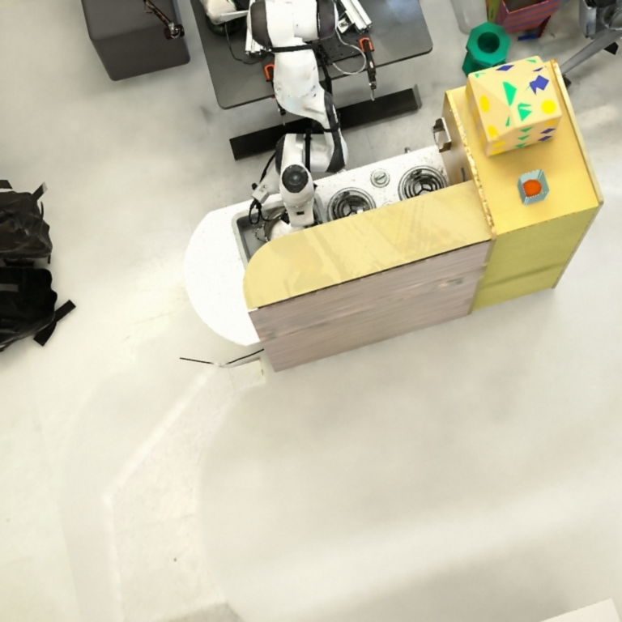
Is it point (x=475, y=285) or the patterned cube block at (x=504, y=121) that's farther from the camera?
point (x=475, y=285)
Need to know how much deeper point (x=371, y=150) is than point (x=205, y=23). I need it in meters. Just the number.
0.65
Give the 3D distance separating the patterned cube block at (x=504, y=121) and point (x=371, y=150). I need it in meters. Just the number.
1.24
